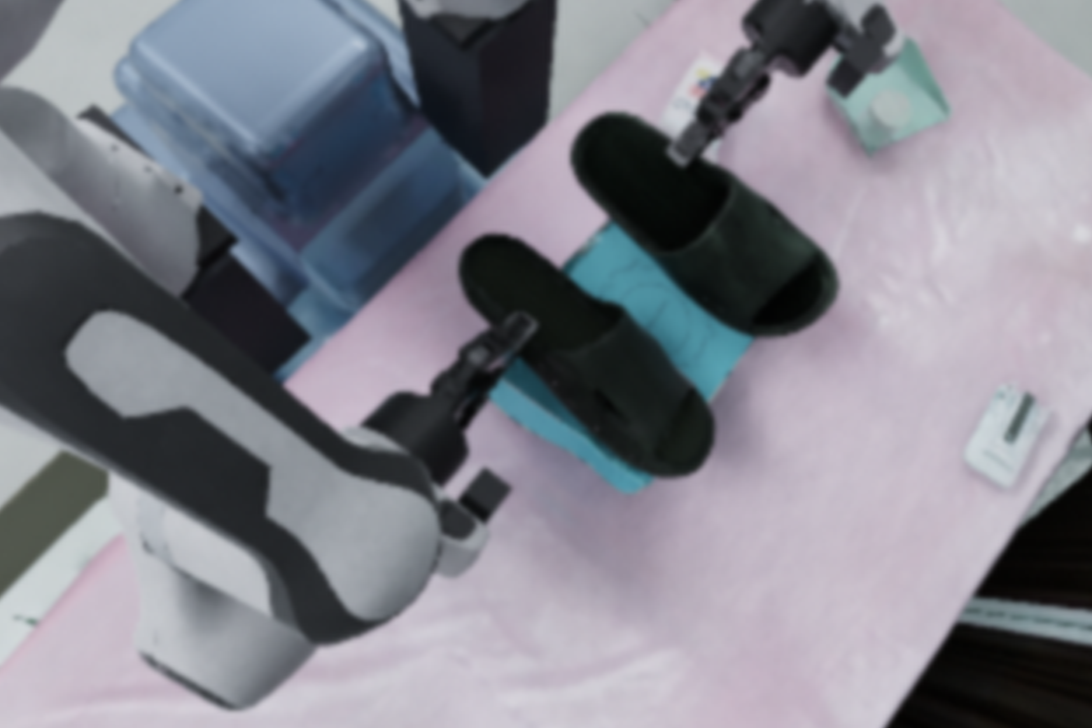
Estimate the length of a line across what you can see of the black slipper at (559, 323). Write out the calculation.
True size ≈ 28.1 cm
Edge pixels: (476, 240), (701, 465)
Size in pixels = √((701 - 476)² + (465 - 240)²) = 318 px
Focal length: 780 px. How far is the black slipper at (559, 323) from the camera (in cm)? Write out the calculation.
Distance from the camera = focal length · true size / size in pixels = 780 · 28.1 / 318 = 68.9 cm
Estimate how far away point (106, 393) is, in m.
0.26
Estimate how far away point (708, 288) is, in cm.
69.8
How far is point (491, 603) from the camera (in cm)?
79.1
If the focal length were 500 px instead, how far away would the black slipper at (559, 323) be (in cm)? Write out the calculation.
Distance from the camera = focal length · true size / size in pixels = 500 · 28.1 / 318 = 44.2 cm
